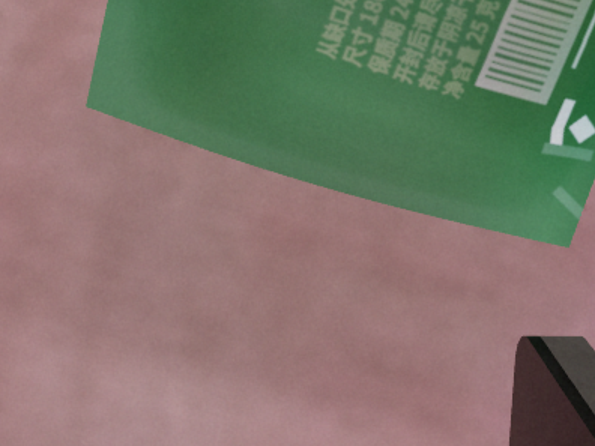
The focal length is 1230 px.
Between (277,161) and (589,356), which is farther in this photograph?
(277,161)

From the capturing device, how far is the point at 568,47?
0.632 feet

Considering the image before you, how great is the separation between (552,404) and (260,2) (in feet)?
0.266

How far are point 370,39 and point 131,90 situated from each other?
0.128 feet

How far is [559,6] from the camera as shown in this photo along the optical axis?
0.619 ft

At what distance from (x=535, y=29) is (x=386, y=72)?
23mm

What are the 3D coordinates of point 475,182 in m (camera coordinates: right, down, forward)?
(0.029, -0.007, 0.204)

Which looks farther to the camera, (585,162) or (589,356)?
(585,162)

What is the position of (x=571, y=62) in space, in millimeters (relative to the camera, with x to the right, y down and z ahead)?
(43, -25, 194)

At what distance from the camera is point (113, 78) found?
19.5cm

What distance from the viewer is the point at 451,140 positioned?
0.652 feet

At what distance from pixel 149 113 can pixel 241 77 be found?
1.6 centimetres

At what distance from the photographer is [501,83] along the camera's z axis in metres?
0.193

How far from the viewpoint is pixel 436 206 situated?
206mm

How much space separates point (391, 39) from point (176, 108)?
3.6 centimetres

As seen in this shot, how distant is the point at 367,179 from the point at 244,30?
0.033 m

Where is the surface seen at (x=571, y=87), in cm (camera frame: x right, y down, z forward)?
(4.3, -2.1, 19.7)

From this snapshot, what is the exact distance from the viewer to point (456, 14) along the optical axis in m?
0.188

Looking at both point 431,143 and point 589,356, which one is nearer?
point 589,356

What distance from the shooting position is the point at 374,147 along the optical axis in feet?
0.658

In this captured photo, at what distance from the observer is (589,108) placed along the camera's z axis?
0.199 metres
